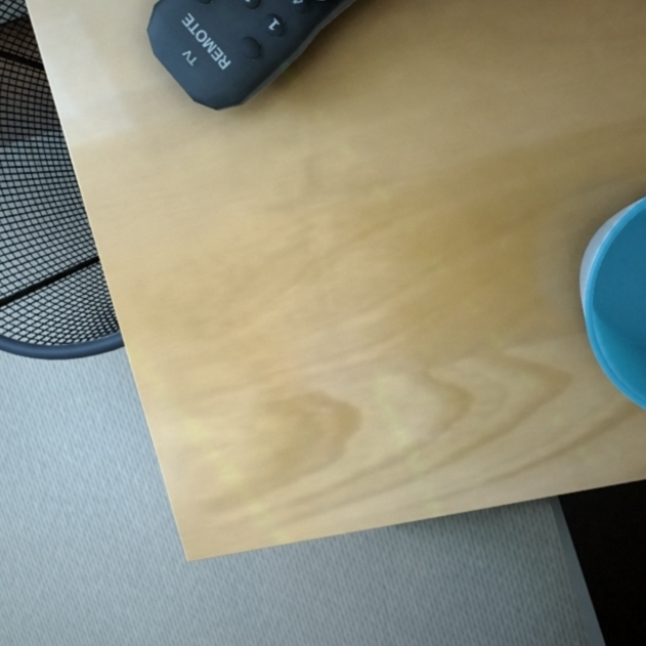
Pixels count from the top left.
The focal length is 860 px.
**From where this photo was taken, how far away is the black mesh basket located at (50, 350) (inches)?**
I'd estimate 29 inches.

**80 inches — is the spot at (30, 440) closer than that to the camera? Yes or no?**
Yes.

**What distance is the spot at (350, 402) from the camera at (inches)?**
15 inches, roughly.

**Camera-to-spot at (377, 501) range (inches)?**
I'd estimate 15 inches.

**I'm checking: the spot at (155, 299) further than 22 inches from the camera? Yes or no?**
No.

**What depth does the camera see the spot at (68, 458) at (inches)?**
49 inches.

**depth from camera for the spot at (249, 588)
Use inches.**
Roughly 49 inches from the viewpoint.

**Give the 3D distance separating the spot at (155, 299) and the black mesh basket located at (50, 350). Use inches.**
Approximately 16 inches.

